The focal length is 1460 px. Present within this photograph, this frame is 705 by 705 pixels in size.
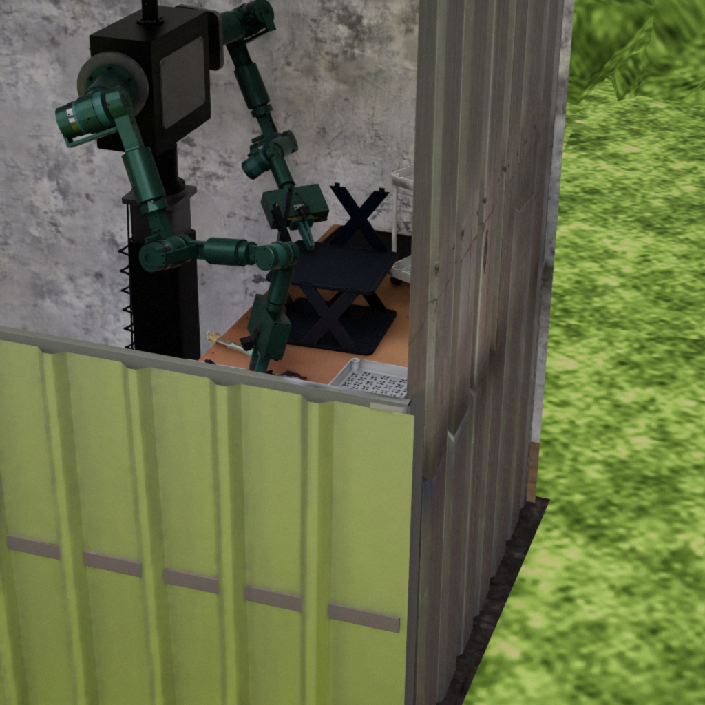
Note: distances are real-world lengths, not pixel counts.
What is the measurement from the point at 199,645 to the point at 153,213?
958mm

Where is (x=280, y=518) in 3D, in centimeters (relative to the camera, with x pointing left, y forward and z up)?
(14.7, 297.0, -33.8)

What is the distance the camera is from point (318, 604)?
3.013 meters

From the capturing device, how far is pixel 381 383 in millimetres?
3305

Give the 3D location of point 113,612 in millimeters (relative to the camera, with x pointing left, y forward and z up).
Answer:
(532, 3247, -580)

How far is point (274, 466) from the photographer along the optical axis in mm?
2918

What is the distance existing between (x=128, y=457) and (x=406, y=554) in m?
0.619

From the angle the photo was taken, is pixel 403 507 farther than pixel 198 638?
No

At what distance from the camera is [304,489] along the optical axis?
2903mm

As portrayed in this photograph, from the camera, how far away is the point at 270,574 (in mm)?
3044

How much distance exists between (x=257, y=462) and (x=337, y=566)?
272mm

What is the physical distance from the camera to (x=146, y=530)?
3.082 m

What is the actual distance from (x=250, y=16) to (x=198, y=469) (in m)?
1.432

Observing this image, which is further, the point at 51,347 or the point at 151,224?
the point at 151,224

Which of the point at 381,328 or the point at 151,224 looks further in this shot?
the point at 381,328

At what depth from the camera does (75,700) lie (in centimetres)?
340.6

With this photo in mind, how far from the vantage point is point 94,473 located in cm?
308.8
